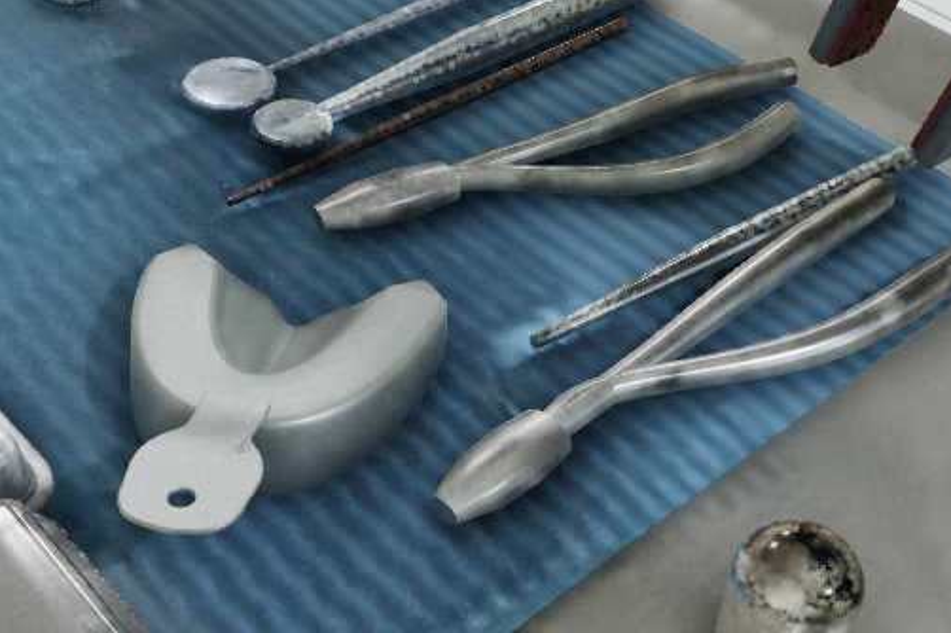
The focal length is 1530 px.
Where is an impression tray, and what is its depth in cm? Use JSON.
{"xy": [324, 395], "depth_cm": 29.2}
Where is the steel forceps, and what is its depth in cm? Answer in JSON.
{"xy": [707, 88], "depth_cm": 40.5}
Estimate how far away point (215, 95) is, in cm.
38.8
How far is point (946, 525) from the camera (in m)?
0.302
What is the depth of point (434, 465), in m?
0.301
